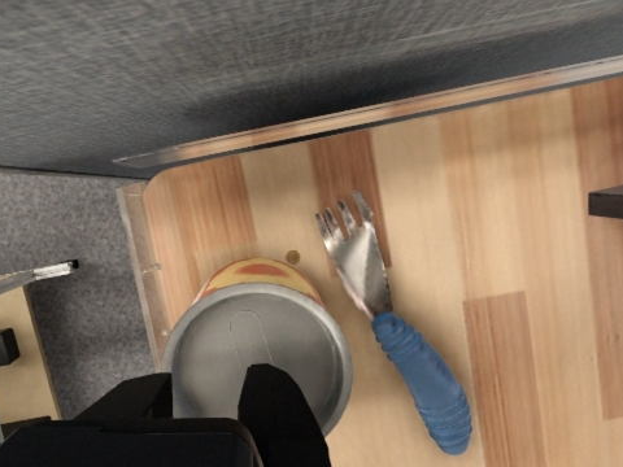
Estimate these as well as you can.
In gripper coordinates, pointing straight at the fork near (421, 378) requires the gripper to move down.
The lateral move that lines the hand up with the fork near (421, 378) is 87mm to the right.
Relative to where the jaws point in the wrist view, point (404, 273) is 23mm up.
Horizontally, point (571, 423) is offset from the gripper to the right.
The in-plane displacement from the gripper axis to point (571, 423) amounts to 171mm to the right and 54mm down.
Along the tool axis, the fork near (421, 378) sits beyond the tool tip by 61mm.
